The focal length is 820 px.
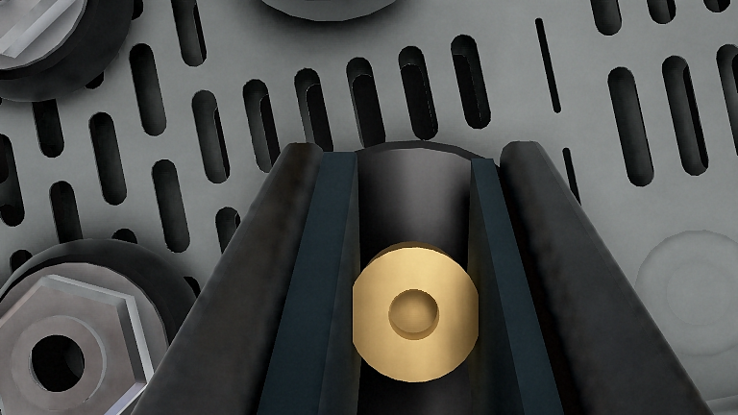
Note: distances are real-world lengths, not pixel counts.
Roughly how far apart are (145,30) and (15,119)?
0.022 metres

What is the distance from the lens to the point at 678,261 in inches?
4.39

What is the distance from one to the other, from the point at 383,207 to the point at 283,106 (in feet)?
0.120

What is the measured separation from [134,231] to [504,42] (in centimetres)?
5.8

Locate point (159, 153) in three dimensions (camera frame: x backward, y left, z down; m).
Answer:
(-0.115, 0.030, -0.008)

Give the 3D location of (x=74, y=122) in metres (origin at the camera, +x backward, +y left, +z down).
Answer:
(-0.116, 0.042, -0.012)

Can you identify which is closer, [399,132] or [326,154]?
[326,154]

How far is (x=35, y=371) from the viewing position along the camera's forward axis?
0.106 meters

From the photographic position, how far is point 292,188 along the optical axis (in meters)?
0.065

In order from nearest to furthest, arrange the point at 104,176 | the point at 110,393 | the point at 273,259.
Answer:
the point at 273,259 < the point at 110,393 < the point at 104,176

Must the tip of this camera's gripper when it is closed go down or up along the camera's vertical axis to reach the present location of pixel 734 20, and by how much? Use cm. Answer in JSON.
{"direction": "up", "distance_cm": 3.0}

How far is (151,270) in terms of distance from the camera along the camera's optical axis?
108 mm

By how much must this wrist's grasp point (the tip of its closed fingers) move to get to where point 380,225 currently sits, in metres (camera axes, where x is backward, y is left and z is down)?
(-0.004, 0.003, -0.003)

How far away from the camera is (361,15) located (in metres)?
0.109

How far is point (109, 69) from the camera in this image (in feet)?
0.380

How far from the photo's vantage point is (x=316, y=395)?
0.138 ft

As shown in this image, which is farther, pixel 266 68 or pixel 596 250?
pixel 266 68

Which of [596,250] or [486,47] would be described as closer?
[596,250]

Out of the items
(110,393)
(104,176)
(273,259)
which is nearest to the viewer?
(273,259)

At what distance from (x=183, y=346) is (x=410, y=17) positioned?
0.078m

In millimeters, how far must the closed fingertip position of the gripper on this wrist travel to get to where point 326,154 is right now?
13

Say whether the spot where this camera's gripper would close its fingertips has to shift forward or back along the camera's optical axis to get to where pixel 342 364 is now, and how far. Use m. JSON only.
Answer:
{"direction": "back", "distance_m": 0.023}

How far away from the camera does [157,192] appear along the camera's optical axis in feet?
0.423

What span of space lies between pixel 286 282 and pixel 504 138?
0.066m

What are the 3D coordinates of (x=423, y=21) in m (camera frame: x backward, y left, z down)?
(-0.114, -0.008, -0.026)

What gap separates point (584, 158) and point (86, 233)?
70 mm

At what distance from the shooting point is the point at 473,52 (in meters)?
0.127
